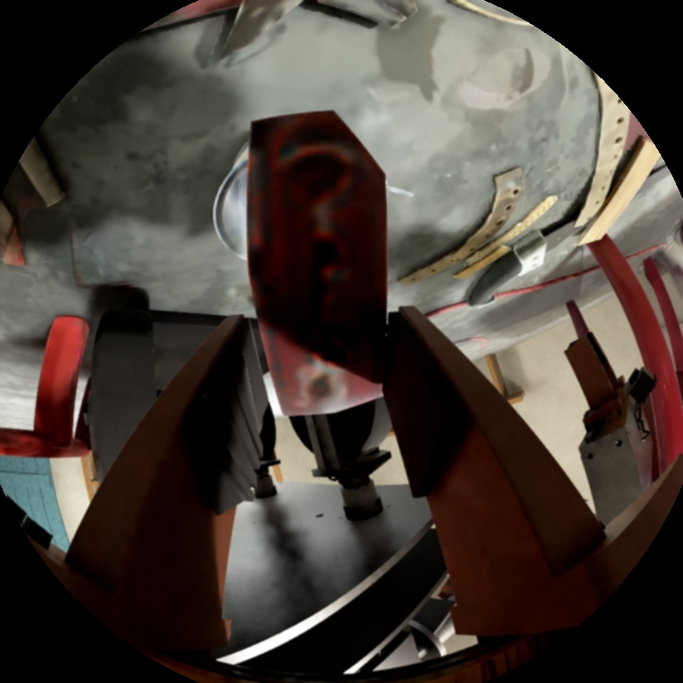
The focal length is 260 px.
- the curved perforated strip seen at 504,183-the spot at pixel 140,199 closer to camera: spot at pixel 140,199
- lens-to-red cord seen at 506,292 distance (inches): 16.6
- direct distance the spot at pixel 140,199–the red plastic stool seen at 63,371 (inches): 7.4
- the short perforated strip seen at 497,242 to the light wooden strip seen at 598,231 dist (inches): 8.0
